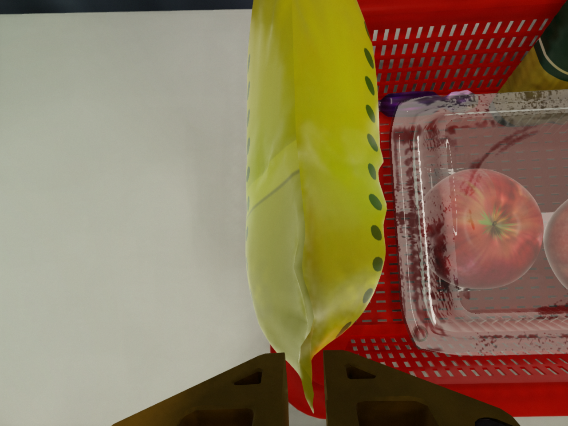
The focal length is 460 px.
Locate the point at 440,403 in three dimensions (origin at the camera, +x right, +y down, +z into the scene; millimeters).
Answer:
(23, 28, 68)

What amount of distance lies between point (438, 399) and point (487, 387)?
0.220 meters

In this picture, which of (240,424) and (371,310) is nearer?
(240,424)

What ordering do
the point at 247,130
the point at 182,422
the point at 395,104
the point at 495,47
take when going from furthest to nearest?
the point at 395,104, the point at 495,47, the point at 247,130, the point at 182,422

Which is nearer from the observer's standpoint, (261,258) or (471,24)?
(261,258)

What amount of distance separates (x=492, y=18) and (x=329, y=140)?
0.787 feet

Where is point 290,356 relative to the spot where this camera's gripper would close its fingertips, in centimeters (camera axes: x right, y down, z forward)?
(-0.3, 0.1, 1.1)

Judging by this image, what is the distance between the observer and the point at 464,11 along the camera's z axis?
29.6 cm

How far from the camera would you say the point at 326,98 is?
128 mm

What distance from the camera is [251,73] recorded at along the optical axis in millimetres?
154

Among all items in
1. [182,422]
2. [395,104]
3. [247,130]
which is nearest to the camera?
[182,422]

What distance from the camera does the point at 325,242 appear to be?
0.115m

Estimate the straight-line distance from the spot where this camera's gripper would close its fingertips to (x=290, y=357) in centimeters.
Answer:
1.1

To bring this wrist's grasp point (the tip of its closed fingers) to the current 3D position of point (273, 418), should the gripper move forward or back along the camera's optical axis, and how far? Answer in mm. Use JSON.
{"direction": "back", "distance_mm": 28}

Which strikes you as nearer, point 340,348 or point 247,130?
point 247,130

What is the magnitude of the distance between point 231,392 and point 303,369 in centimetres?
1.4

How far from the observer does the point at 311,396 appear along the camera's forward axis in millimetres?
70

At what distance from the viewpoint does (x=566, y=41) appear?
291 millimetres

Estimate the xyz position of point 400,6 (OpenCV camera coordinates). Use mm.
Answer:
(74, -131, 295)

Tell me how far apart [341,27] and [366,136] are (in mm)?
34

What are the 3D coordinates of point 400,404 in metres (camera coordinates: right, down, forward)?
(0.018, 0.029, 0.070)

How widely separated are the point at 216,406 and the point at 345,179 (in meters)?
0.080

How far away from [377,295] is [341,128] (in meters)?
0.253

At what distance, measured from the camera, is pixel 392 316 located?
0.363 meters

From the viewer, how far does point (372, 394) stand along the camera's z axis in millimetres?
71

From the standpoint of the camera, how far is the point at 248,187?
15.7cm

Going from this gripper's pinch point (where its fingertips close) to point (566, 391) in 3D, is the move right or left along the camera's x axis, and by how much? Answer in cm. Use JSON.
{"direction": "right", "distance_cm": 15.0}
